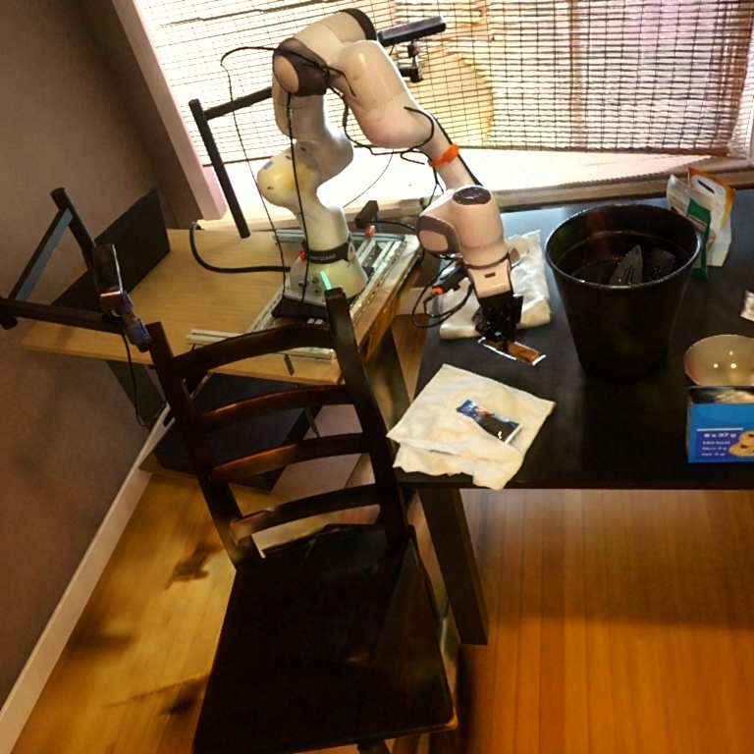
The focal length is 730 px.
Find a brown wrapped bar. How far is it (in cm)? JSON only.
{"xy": [531, 359], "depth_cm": 148.0}
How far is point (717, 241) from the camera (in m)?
1.65
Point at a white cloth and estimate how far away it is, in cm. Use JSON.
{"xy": [443, 448], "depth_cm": 137.5}
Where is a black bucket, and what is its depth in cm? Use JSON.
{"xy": [620, 340], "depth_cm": 135.8}
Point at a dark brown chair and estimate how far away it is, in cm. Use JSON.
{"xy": [343, 648], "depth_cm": 149.7}
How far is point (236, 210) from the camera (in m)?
2.20
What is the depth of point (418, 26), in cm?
182.3
